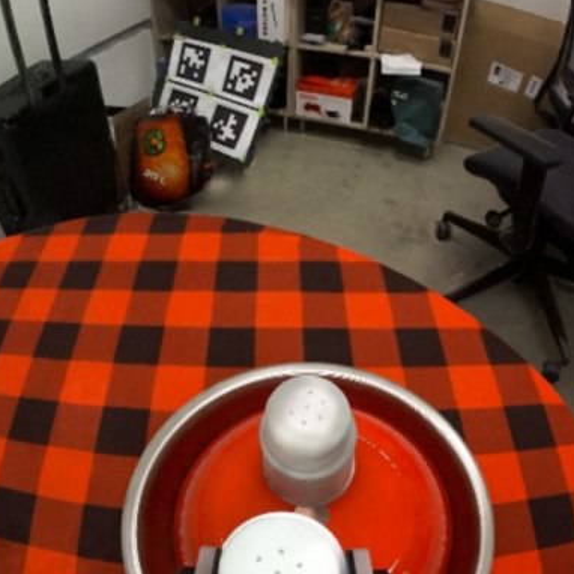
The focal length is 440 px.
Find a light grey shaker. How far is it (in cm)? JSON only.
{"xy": [317, 413], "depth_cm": 13.9}
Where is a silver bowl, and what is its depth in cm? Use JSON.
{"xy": [466, 511], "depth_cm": 21.2}
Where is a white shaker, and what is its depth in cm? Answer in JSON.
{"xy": [256, 568], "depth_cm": 8.8}
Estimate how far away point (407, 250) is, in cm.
154.3
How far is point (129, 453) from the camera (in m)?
0.295
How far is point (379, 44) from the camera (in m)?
1.654
